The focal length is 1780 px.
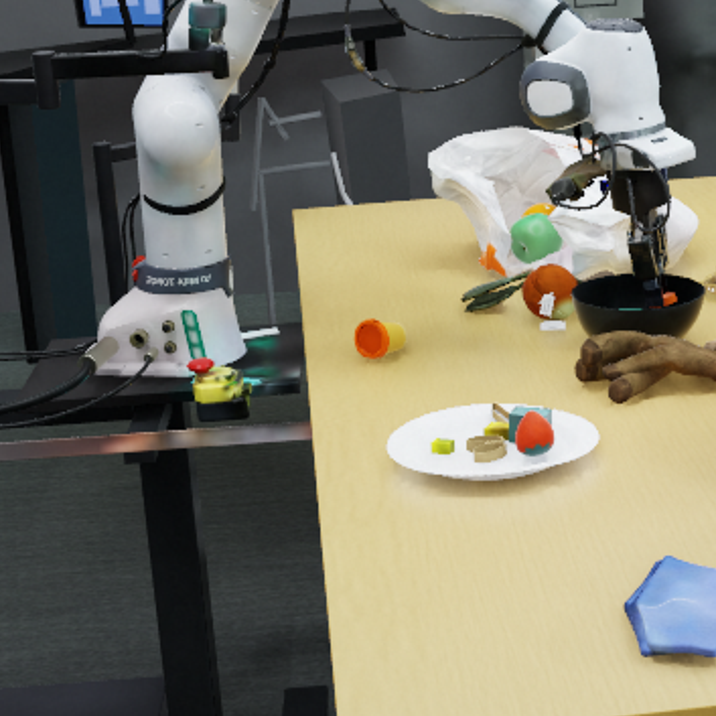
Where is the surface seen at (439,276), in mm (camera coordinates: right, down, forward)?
(119, -119, 2607)

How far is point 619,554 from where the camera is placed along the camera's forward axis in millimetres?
1640

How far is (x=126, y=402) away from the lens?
241.6 cm

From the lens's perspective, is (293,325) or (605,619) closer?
(605,619)

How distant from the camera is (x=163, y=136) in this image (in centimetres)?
230.1

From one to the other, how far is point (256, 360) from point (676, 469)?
0.84 meters

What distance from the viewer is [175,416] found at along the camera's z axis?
8.355ft

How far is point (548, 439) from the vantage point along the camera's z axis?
186.1cm

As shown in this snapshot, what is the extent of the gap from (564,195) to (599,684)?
2.729 ft

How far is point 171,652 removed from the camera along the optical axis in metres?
2.66

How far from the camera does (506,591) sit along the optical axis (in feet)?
5.21

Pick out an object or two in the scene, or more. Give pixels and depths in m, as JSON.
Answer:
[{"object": "brown toy moose", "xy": [635, 351], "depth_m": 2.083}, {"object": "white plate", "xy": [570, 445], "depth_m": 1.904}, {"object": "blue angular slab", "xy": [670, 599], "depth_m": 1.501}]

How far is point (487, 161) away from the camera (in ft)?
8.87

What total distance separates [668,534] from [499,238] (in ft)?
3.14

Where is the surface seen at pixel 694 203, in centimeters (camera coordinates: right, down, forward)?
(56.2, -25.7, 292.9)

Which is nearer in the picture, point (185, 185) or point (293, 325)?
point (185, 185)

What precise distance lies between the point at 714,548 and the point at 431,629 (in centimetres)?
29.2
